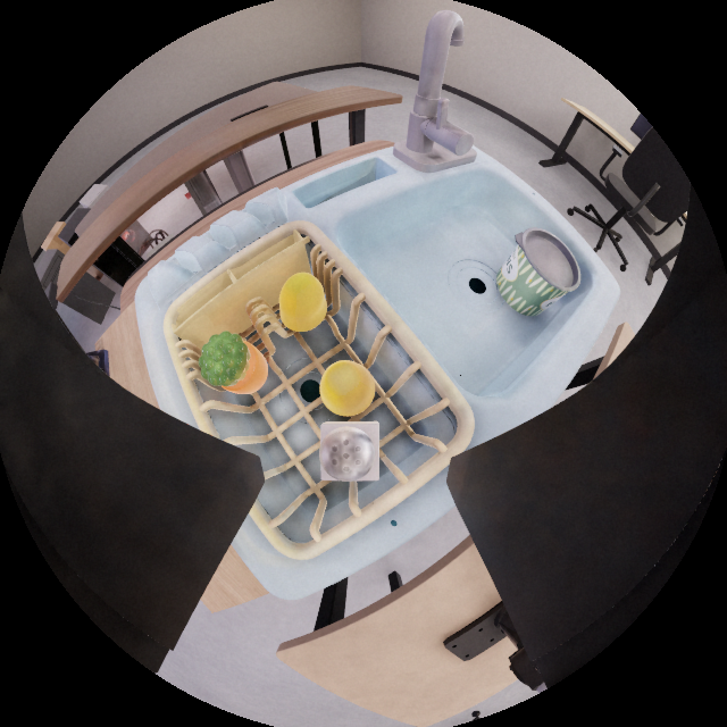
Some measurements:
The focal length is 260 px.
I wonder if the yellow toy food at (358, 385) is further away from the camera than the toy vegetable at (230, 360). Return JSON. -> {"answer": true}
I wonder if the salt shaker at (350, 448) is further away from the camera than the yellow dish rack at (232, 286). Return JSON. -> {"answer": false}
I wonder if pixel (426, 591) is further away from the camera than pixel (450, 453). Return JSON. -> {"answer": true}
I wonder if pixel (304, 565) is further away from the camera than pixel (442, 223). Return JSON. -> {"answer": false}
I wonder if pixel (299, 546) is further away from the camera than pixel (611, 286). Return JSON. -> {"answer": false}
Give the depth of the gray faucet spout at (426, 99) relative to the camera. Measure in inches. Return JSON. -> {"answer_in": 5.0}
What's the z-distance of pixel (350, 569) from the camera? Measure in inches. Return JSON. -> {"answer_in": 4.3}
